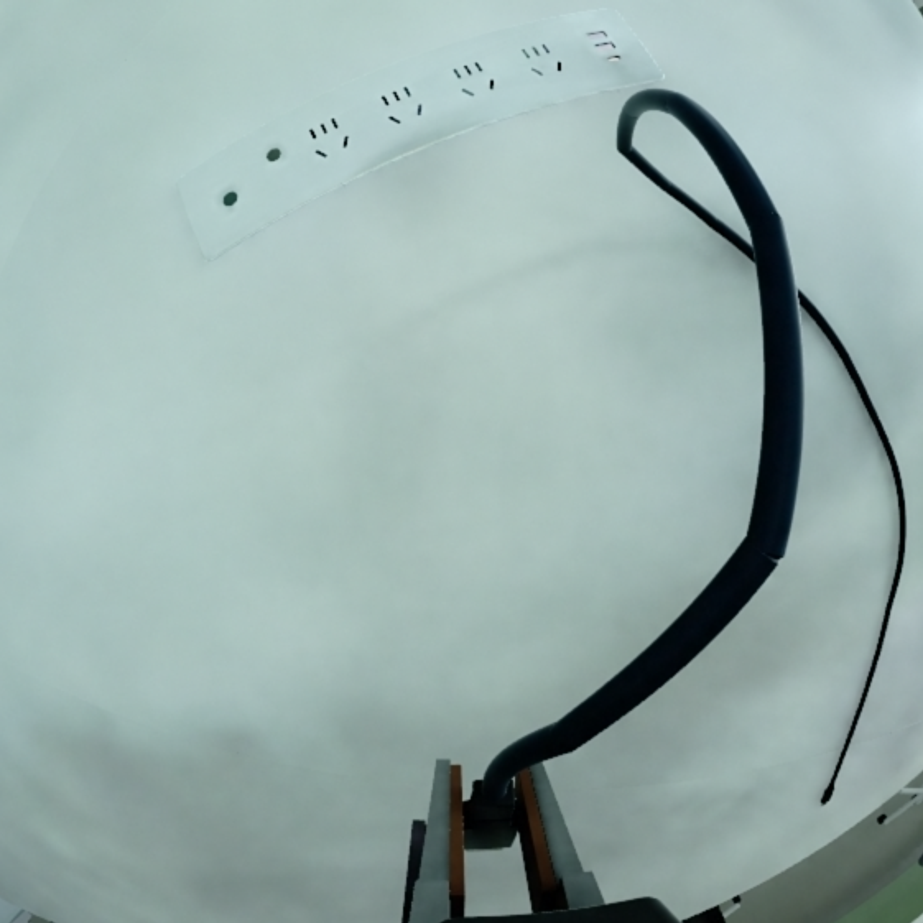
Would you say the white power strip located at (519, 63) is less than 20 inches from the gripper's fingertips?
Yes

